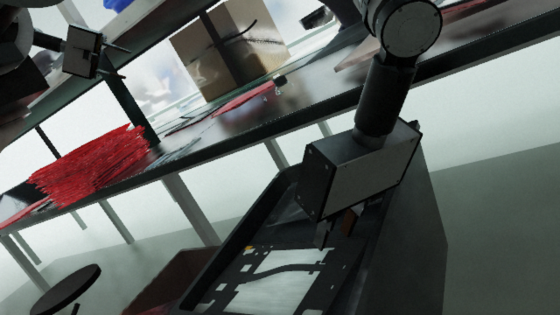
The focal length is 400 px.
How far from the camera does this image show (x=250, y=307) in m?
0.530

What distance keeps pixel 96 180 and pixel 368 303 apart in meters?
1.020

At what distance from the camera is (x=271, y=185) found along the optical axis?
0.843 metres

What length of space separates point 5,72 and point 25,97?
6.6 cm

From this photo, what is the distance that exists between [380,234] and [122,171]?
3.434 feet

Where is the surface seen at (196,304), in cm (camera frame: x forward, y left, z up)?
(60.3, 12.5, -22.0)

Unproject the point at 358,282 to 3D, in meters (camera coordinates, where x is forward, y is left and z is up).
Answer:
(0.415, -0.080, -0.128)

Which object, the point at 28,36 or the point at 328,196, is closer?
the point at 328,196

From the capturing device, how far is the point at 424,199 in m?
0.696

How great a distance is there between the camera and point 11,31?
0.614 metres

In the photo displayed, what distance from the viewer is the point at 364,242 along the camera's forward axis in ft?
1.744

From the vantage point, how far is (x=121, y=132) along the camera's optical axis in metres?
1.404

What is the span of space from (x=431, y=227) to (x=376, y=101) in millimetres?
387

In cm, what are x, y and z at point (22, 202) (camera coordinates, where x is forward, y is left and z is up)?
(188.6, 120.2, -21.0)

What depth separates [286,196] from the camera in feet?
2.588

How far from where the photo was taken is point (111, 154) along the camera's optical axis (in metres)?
1.285

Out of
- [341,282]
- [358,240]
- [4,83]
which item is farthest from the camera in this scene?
[4,83]

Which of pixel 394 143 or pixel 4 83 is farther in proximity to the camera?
pixel 4 83

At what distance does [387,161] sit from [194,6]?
1.573 metres

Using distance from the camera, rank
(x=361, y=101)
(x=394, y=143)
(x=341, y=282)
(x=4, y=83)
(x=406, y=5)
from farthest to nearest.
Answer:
(x=4, y=83) → (x=341, y=282) → (x=394, y=143) → (x=361, y=101) → (x=406, y=5)

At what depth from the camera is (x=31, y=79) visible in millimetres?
668

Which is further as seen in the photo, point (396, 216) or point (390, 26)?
point (396, 216)

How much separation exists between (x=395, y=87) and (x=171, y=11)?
1.458 metres
